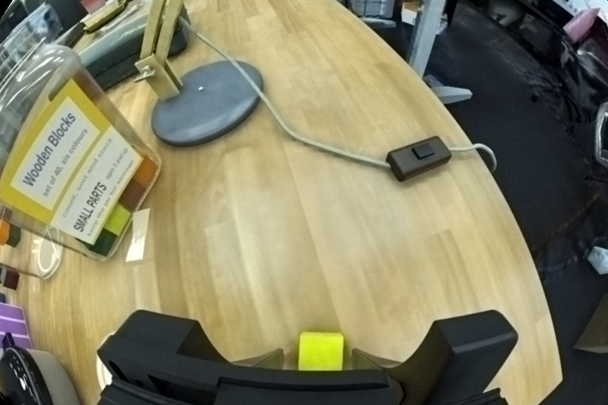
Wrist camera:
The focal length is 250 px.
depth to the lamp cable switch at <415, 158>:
0.188 m
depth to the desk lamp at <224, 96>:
0.232 m
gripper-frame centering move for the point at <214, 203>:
0.088 m left, 0.074 m up
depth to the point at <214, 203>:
0.199 m
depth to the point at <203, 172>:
0.213 m
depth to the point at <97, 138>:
0.130 m
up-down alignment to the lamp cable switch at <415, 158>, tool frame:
0.113 m up
